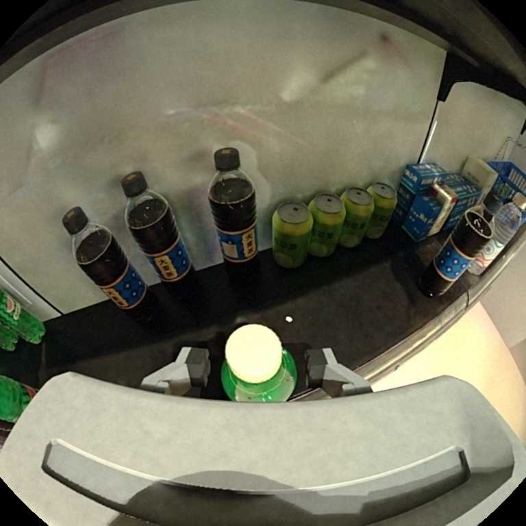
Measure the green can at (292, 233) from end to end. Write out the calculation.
Actual size ≈ 12.0 cm
Edges: (292, 201), (292, 267)
Apparent size = 267 - 201 = 66 px
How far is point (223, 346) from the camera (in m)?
0.35
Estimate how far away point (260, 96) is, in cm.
23.7
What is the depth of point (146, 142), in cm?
23.0
